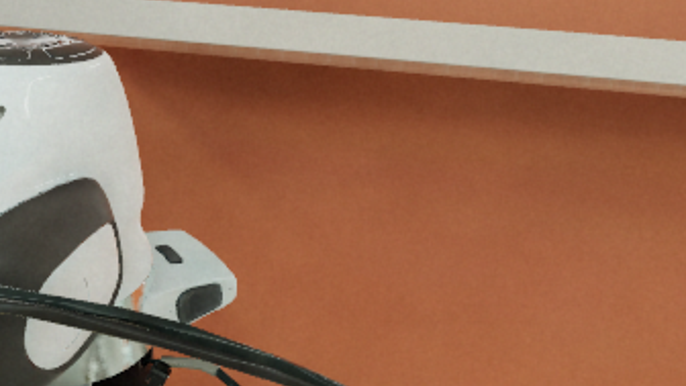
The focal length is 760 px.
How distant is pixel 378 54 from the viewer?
53.0cm

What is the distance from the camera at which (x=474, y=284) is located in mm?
736

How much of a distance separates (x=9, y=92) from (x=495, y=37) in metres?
0.313

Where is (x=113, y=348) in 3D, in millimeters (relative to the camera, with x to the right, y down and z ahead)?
(-119, 81, 410)

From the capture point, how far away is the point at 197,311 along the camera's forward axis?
17.81 inches

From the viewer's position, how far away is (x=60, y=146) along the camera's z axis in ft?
1.093

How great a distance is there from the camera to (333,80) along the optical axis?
74.6 centimetres

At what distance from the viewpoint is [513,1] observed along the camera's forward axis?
0.698 m

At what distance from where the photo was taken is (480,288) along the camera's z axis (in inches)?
28.93

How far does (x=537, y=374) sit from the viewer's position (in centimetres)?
73.1

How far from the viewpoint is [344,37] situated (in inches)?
21.07

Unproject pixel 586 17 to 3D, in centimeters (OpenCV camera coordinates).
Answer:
(22.5, -16.1, 68.5)

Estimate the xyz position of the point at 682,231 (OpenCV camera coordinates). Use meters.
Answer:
(0.315, 0.036, 0.686)
